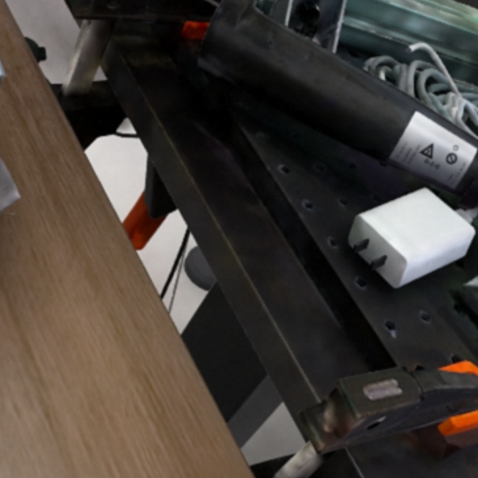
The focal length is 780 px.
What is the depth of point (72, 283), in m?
0.331
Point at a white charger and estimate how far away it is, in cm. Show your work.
Position in the image: (398, 237)
Edge pixels: (404, 196), (434, 270)
Span in pixels = √((434 - 404)² + (270 - 196)²) = 80 px
Actual span ≈ 4.0 cm
Distance = focal length × actual span / span in pixels = 780 × 4.0 / 80 = 39.0 cm
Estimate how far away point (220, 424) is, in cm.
31.4
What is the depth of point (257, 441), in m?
1.194
